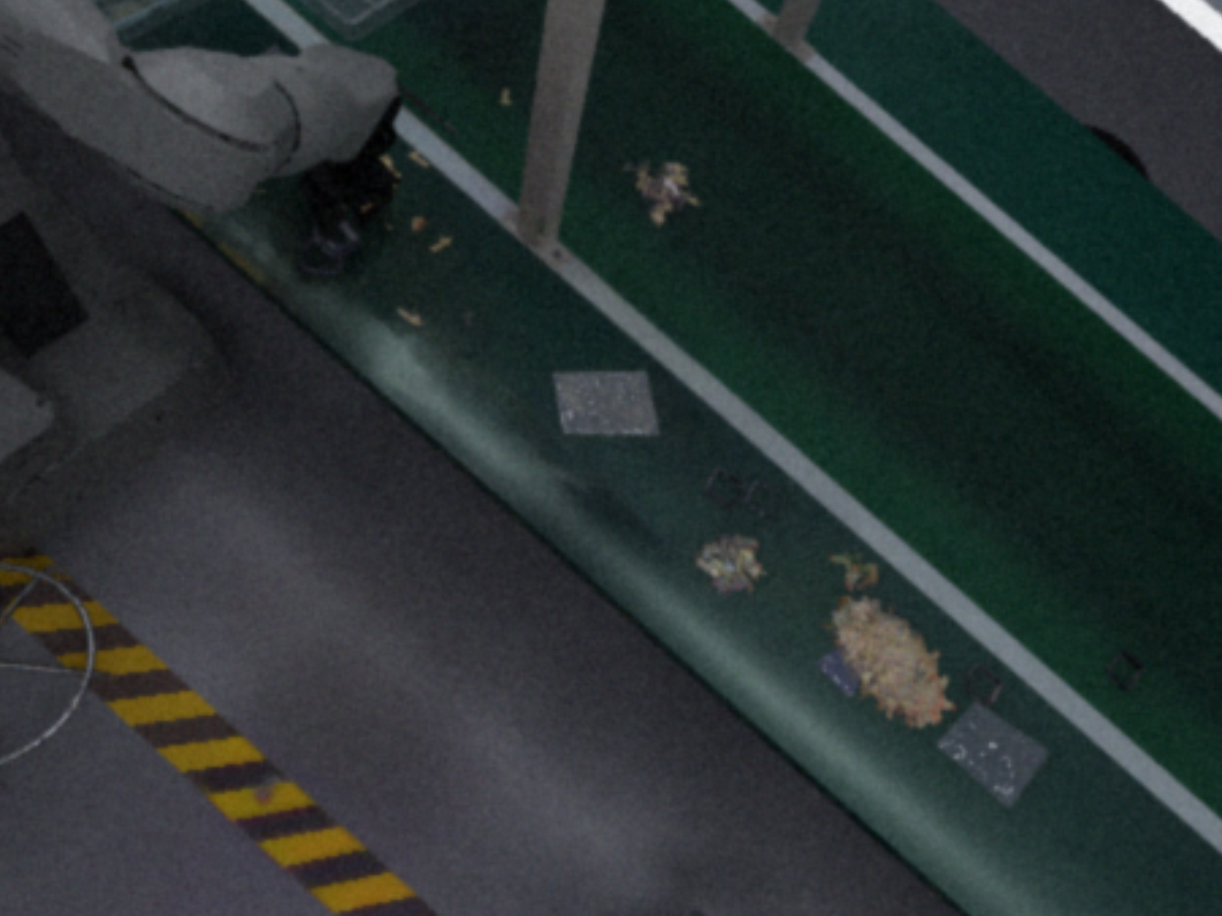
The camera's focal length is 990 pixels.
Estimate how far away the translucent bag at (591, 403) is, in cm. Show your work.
Physical span ≈ 13.1 cm
Edge pixels: (558, 403), (652, 403)
Apparent span = 652 − 558 = 94 px
Depth = focal length × physical span ÷ apparent span = 990 × 13.1 ÷ 94 = 138.0 cm
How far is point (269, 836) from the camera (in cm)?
176.7
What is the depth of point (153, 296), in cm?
181.3
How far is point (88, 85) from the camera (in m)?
0.72
